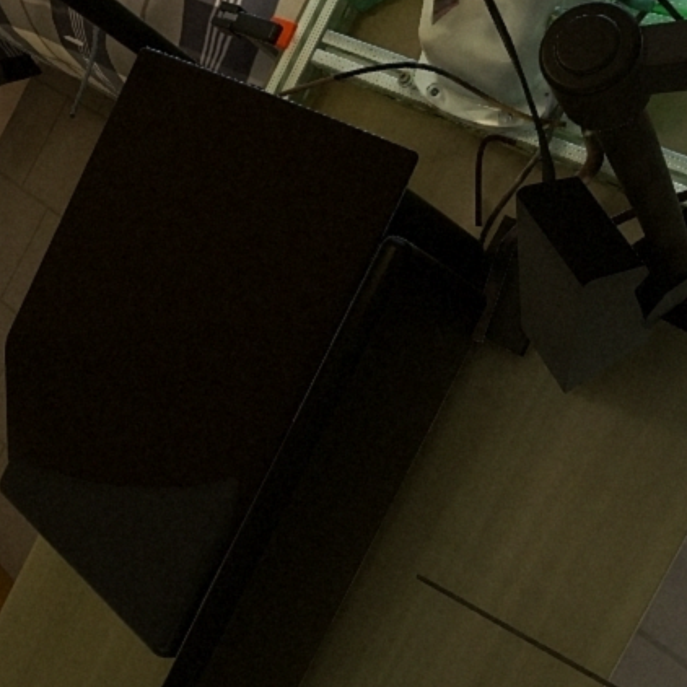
point-to-point distance pixel [251, 54]–the computer at [233, 227]: 512 mm
the computer at [233, 227] depth: 612 mm
distance camera to pixel [663, 280]: 570 mm
pixel [538, 427] distance from viewpoint: 661 mm
farther one between pixel [251, 54] and pixel [581, 389]: pixel [251, 54]
